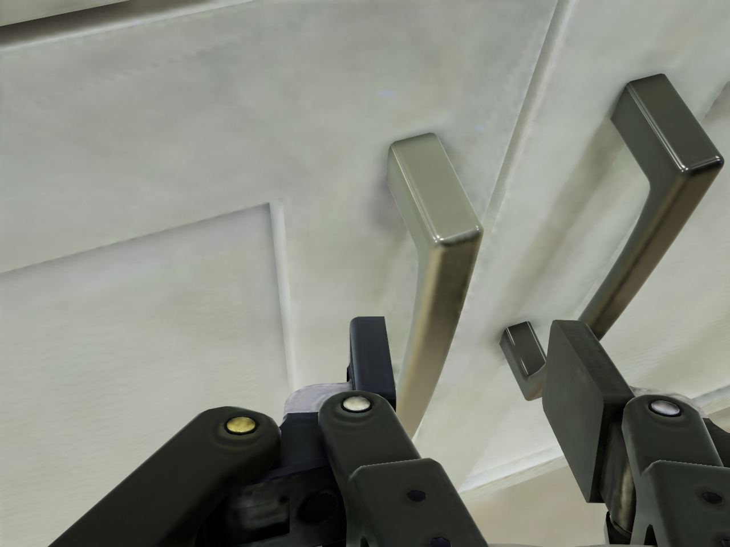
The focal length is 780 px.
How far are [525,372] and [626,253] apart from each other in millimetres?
106

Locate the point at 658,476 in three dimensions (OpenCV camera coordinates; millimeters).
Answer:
(38, 26, 101)

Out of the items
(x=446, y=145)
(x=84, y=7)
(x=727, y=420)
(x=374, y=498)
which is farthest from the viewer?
(x=727, y=420)

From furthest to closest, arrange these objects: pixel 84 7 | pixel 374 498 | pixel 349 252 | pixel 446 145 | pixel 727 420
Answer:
pixel 727 420, pixel 349 252, pixel 446 145, pixel 84 7, pixel 374 498

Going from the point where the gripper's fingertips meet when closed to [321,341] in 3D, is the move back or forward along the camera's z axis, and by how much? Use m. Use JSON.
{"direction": "forward", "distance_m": 0.085}

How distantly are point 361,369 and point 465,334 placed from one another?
16.4 cm

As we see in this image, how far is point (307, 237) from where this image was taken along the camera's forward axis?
196 millimetres

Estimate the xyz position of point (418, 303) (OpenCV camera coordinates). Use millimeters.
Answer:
(13, 7, 185)

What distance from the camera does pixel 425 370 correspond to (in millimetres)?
220

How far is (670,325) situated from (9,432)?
33.3 cm

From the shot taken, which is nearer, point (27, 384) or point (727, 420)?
point (27, 384)

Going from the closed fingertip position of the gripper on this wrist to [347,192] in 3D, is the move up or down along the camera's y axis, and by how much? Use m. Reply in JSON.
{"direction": "up", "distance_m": 0.038}

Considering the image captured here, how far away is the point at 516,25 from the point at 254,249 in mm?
92

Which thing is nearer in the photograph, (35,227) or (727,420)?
(35,227)

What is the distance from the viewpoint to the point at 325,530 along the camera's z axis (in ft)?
0.399

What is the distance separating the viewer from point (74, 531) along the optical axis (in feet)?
0.303

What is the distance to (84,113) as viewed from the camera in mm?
135

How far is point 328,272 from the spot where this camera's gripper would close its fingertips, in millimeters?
58

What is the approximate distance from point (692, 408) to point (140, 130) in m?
0.107

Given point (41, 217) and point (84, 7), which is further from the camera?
point (41, 217)

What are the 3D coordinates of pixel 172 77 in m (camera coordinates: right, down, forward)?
(-0.033, -0.034, 0.135)

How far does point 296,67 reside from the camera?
14.3cm

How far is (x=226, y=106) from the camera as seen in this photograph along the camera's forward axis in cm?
14.5

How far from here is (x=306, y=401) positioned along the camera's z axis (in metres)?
0.134

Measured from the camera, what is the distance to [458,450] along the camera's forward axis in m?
0.474

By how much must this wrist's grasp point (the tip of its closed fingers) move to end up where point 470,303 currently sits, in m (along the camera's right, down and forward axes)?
(0.016, -0.008, 0.102)

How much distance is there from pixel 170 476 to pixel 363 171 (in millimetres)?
95
